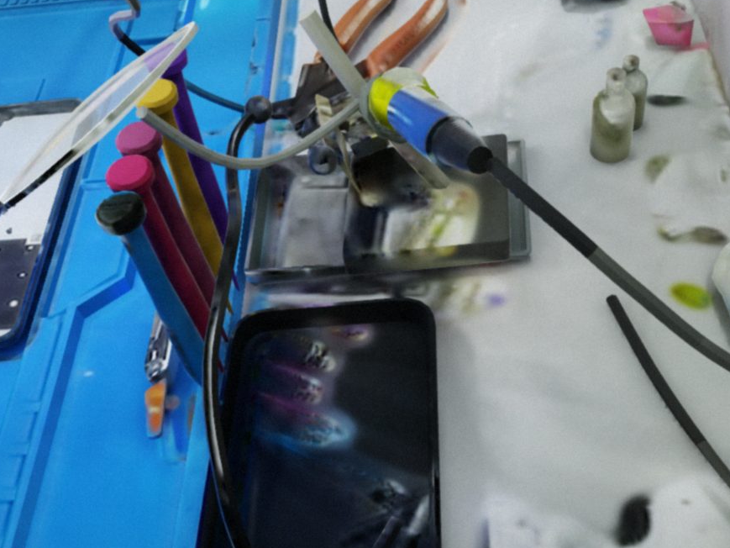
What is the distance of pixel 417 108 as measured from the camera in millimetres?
302

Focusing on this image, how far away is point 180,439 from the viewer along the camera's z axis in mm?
376

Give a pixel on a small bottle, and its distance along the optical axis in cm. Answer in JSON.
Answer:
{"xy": [617, 118], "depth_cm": 43.0}

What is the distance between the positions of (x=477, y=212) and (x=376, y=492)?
126 mm

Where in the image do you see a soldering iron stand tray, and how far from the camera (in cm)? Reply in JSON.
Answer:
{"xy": [388, 216], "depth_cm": 42.0}

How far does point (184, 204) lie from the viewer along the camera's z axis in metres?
0.35

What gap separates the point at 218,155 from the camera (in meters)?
0.33

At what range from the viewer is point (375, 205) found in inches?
16.73

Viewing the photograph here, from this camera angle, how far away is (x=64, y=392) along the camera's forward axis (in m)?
0.40

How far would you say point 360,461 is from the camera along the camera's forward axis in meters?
0.36

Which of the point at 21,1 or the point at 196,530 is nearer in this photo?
the point at 196,530

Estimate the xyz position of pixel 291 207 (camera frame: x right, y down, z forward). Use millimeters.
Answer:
(-33, -30, 451)

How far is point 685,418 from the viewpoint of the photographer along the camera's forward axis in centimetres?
35.6

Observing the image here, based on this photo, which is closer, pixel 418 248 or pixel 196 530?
pixel 196 530

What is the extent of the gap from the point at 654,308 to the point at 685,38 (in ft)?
0.97

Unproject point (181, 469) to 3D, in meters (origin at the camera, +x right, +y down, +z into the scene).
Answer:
(-0.067, 0.071, 0.368)

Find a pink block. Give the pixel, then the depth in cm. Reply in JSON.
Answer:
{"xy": [666, 18], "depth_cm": 48.6}

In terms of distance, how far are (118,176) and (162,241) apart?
0.100 feet

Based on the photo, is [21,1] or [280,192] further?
[21,1]

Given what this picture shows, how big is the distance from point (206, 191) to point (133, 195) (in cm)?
8.4

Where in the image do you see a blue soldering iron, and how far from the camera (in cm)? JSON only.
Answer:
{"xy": [402, 90], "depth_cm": 33.4}

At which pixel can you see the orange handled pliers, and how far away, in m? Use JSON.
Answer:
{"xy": [424, 16], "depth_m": 0.517}
